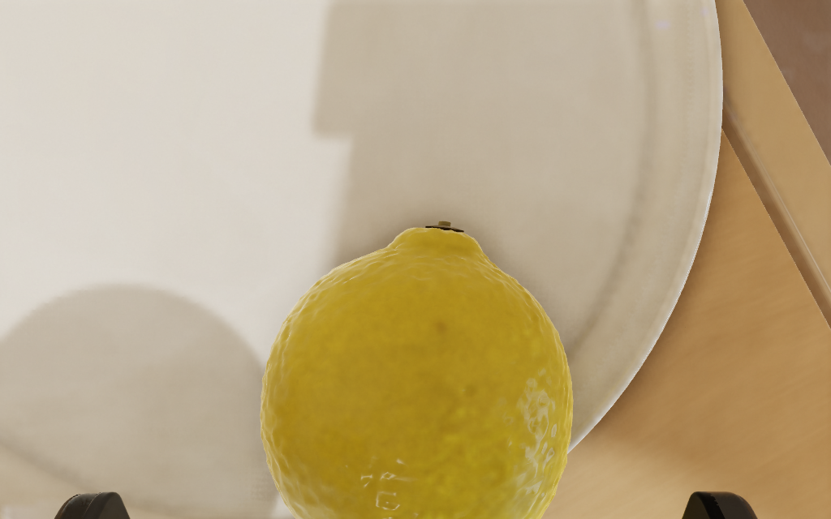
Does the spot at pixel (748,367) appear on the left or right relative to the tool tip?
right
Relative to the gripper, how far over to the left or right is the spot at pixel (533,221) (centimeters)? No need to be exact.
4 right
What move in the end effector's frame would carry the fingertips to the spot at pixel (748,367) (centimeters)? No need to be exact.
11 right / 4 down / 7 forward
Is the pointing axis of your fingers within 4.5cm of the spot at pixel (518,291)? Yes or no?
yes
